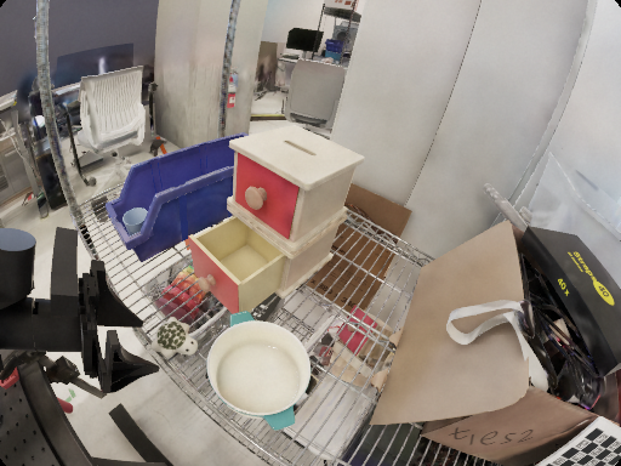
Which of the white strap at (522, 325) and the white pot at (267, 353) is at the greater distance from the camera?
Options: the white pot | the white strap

the white pot

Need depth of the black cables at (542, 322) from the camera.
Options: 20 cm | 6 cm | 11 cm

20 cm

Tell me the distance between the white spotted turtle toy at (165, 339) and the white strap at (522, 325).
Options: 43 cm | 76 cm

43 cm

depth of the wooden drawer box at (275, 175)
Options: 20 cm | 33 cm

33 cm

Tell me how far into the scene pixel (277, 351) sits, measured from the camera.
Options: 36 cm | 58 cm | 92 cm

36 cm

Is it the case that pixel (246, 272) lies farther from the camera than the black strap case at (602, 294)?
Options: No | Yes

Yes

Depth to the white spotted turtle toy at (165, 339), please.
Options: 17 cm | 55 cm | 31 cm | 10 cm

31 cm

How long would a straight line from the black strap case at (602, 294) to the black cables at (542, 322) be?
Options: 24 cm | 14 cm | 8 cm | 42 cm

14 cm

